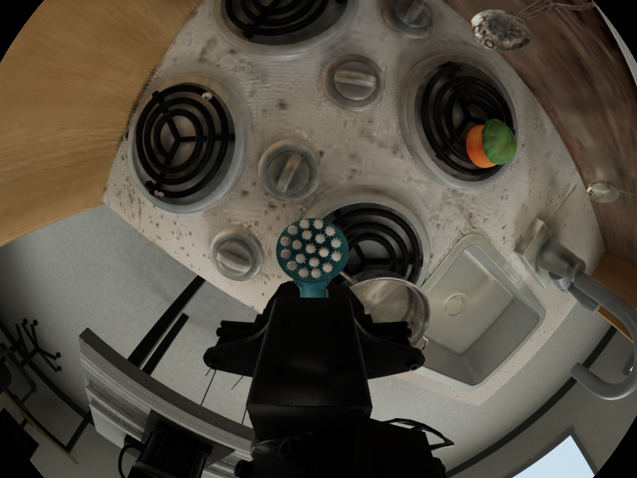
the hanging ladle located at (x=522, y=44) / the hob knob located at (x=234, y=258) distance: 0.303 m
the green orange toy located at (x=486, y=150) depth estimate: 0.149 m
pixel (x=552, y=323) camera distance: 0.279 m
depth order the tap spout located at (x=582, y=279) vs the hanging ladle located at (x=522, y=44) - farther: The tap spout
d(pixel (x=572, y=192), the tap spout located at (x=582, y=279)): 0.136 m
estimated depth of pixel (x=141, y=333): 1.043 m
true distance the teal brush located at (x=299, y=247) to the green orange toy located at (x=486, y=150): 0.153 m
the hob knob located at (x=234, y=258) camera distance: 0.217 m
